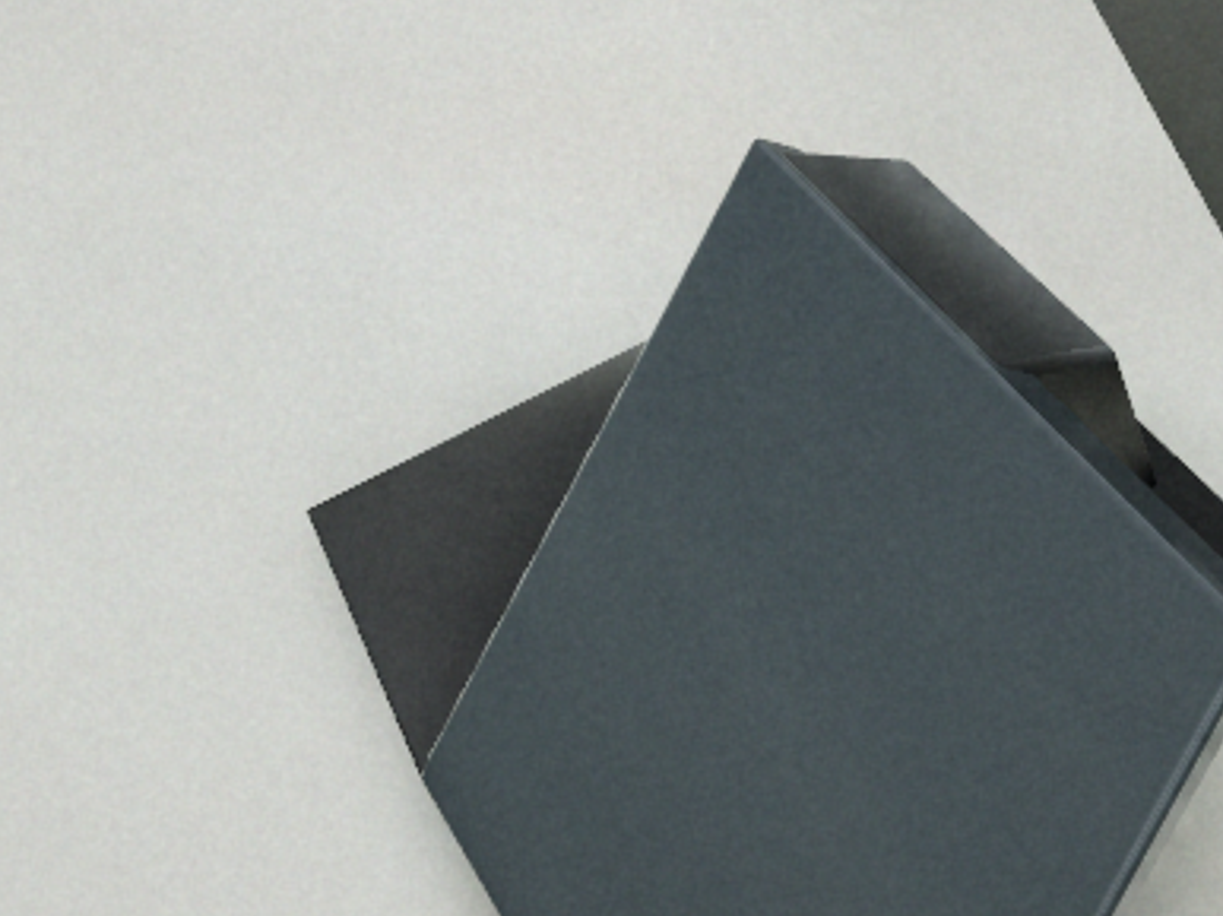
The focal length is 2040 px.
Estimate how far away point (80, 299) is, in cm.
19.0
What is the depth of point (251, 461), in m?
0.177
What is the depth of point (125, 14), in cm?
23.6
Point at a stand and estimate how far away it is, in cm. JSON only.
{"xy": [936, 648], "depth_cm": 12.5}
